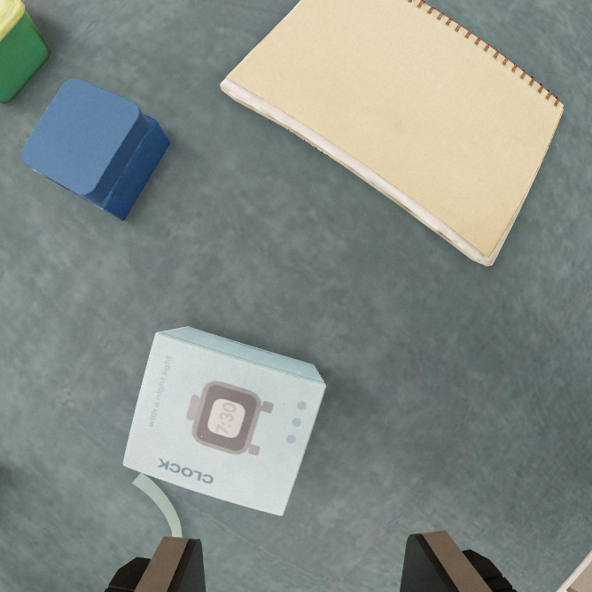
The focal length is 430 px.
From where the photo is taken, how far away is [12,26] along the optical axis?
0.665 ft

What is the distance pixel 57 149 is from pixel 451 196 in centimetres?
23.9

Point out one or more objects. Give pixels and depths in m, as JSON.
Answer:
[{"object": "light blue box", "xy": [233, 391], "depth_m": 0.191}, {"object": "tan notebook", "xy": [441, 154], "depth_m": 0.261}, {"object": "pale green strip", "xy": [143, 485], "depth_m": 0.245}, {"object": "blue block", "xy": [66, 142], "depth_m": 0.205}]

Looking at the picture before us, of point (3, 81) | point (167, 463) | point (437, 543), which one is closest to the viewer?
point (437, 543)

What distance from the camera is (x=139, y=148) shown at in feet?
0.74

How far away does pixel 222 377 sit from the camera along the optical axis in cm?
19.1

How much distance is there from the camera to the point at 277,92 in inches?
10.17

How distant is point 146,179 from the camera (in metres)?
0.26

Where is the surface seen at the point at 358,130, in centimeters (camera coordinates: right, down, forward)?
(4.0, -10.5, 25.9)

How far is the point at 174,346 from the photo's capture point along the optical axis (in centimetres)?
19.0

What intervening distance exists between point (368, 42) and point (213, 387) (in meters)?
0.24

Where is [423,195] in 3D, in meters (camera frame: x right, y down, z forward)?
(0.080, -0.063, 0.260)

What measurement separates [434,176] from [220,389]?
0.605 ft

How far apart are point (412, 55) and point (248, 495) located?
0.29 metres

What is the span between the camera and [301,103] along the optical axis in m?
0.26

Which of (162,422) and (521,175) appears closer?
(162,422)

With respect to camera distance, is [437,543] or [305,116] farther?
[305,116]

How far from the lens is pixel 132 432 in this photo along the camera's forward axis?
0.618 ft
